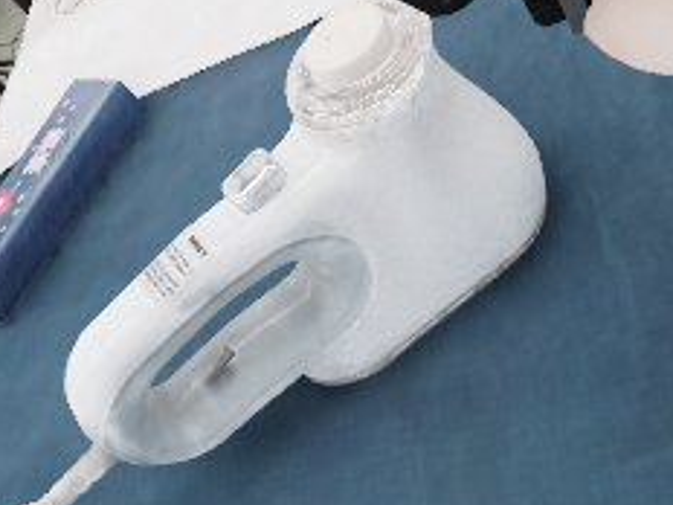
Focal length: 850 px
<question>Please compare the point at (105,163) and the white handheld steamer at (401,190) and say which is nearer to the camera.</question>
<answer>the white handheld steamer at (401,190)</answer>
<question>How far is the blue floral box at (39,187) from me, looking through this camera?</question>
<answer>47.8cm</answer>
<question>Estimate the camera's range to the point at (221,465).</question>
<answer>34.8cm</answer>
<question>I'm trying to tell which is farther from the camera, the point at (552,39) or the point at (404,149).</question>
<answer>the point at (552,39)</answer>
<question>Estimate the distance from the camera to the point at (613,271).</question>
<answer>31.7cm</answer>
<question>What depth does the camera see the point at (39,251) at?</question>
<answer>48.0cm</answer>
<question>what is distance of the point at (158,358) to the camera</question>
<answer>29.0cm</answer>
